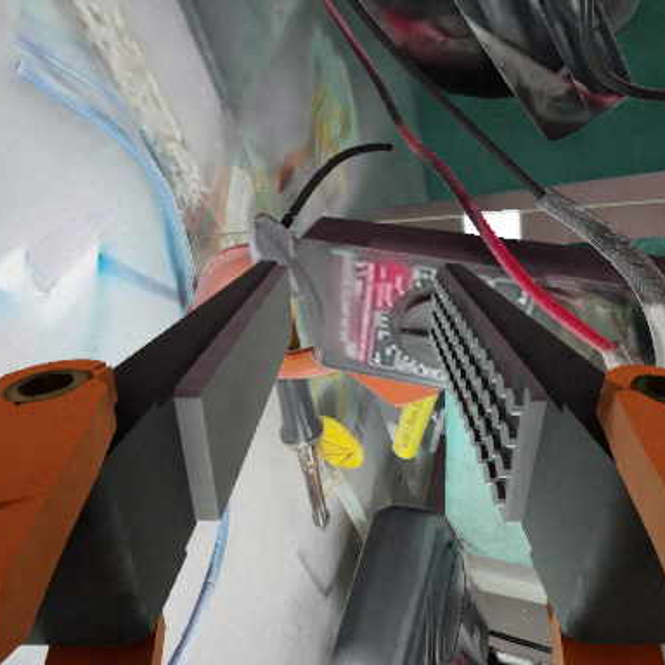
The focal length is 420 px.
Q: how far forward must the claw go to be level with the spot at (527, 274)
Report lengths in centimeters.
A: 3.3 cm from the fingertips.
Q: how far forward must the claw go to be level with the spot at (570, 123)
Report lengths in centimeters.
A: 10.2 cm from the fingertips.
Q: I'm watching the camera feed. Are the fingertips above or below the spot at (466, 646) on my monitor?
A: The fingertips appear above the spot at (466, 646) in the image.
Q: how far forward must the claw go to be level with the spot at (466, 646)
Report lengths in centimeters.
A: 14.8 cm from the fingertips.
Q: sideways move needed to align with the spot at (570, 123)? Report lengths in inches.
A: Just about 3.7 in to the right.
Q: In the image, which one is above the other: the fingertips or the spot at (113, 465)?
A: The fingertips appear above the spot at (113, 465) in the image.
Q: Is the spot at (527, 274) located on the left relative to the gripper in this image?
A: No
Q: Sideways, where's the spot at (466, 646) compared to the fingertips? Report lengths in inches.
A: 3.9 in to the right, roughly.
